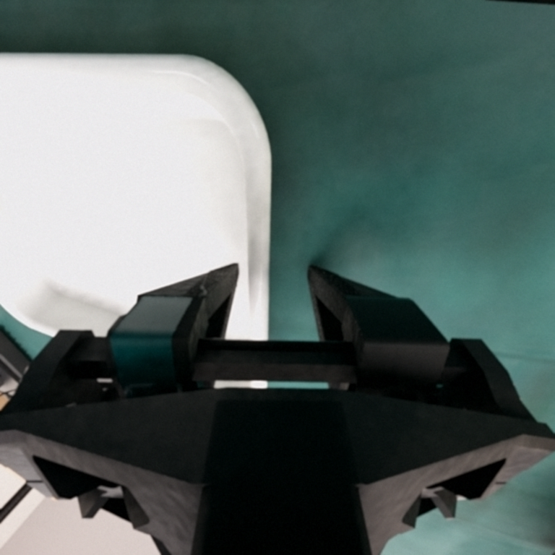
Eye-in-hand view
Tell me how far into the scene the spot at (353, 195) sits, measured from the camera. Measure in m. A rough figure will do. Tell me briefly.
Maybe 0.14 m.
Tell me how far into the scene the spot at (175, 403) sits, measured from the camera. Measure in m. A rough figure will do. Tell me briefly.
Maybe 0.06 m.
Tell me how far into the scene the spot at (155, 78) sits, measured from the camera. Measure in m. A rough figure will do. Tell me briefly.
Maybe 0.10 m.
